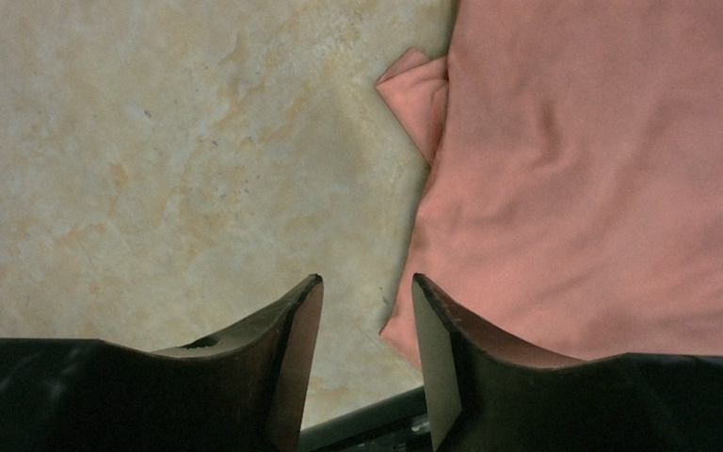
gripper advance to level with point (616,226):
5.7cm
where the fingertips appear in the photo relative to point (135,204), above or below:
below
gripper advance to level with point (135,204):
10.8cm
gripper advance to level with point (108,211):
10.7cm
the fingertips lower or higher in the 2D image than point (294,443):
higher
